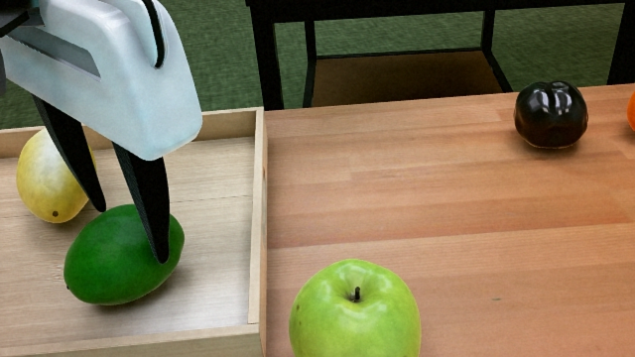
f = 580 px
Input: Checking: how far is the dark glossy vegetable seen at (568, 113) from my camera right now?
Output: approximately 0.525m
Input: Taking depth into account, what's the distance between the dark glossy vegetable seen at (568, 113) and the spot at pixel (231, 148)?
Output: approximately 0.321m
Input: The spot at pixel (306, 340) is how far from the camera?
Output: approximately 0.315m
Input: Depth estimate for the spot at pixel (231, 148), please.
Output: approximately 0.588m
